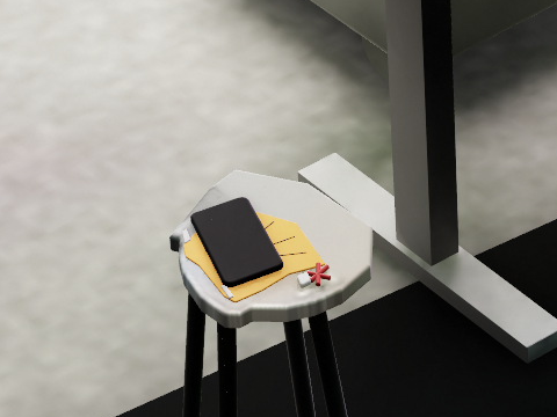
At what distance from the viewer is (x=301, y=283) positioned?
14.501ft

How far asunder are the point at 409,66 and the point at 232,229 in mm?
524

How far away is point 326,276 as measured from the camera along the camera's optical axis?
4427mm

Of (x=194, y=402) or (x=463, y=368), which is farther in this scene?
(x=463, y=368)

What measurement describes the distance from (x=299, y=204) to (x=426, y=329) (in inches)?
21.68

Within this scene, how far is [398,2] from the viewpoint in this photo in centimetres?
487.2

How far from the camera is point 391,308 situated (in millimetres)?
5085

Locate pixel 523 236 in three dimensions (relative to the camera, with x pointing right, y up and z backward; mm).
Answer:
(350, -41, -5193)

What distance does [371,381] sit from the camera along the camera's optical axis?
195.47 inches

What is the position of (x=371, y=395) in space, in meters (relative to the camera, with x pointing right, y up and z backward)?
(0.127, -0.255, -4.942)

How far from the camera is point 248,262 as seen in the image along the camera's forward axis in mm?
4453

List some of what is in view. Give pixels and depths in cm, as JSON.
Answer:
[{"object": "phone", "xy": [226, 246], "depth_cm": 448.0}, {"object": "white stool", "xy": [289, 217], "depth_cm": 453.5}]

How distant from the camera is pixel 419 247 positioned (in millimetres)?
5109

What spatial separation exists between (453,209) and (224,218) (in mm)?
630

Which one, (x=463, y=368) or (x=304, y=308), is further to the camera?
(x=463, y=368)

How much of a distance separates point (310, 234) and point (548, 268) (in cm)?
71.8

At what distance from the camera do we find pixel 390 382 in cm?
496.1
